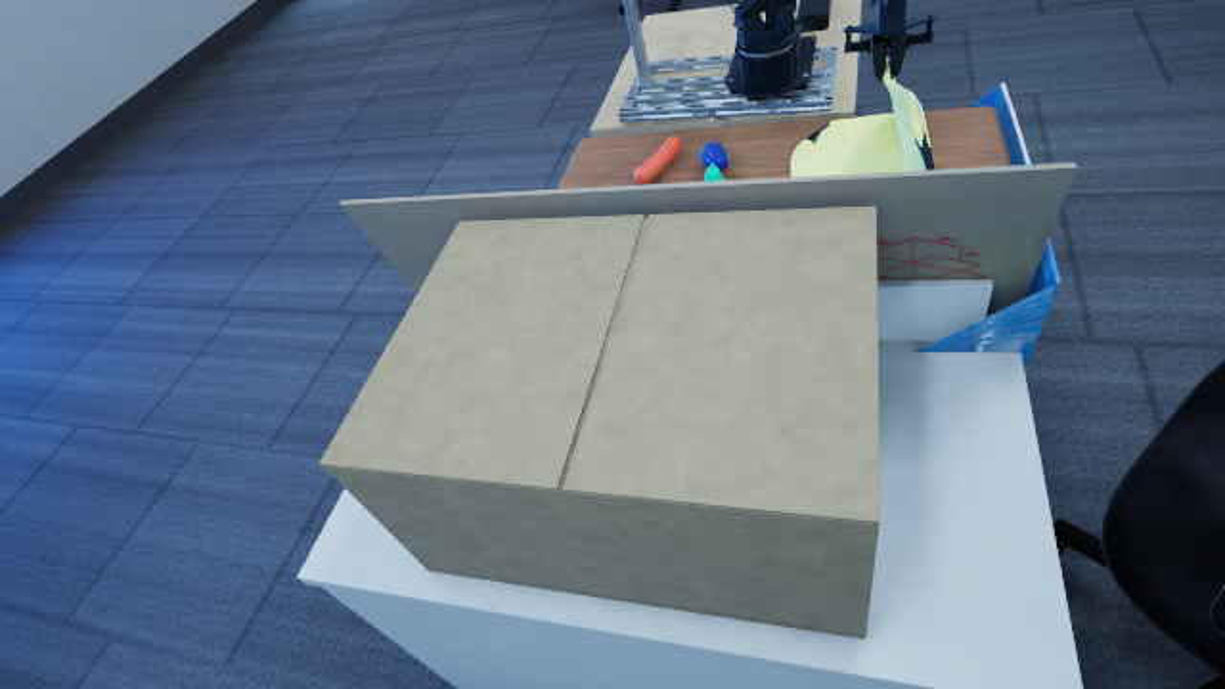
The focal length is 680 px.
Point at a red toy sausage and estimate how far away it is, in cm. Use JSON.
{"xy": [659, 159], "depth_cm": 105.9}
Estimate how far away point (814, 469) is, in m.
0.524
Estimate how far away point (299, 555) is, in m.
1.540
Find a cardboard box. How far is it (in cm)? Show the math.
Location: (617, 404)
Edge pixels: (342, 422), (878, 422)
Size in pixels = 878 - 342 = 536 px
True size ~ 49.7 cm
Distance = focal length * true size / size in pixels = 680 * 49.7 / 536 = 63.1 cm
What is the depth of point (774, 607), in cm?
65.2
